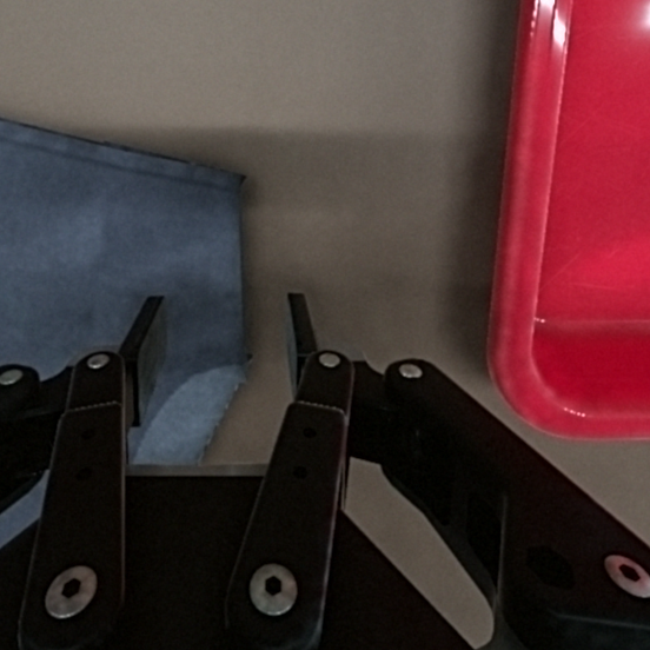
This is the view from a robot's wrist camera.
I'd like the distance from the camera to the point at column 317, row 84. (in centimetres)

15.3

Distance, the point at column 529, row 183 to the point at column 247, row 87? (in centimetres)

10.3

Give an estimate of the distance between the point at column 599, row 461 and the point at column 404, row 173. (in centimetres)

16.8

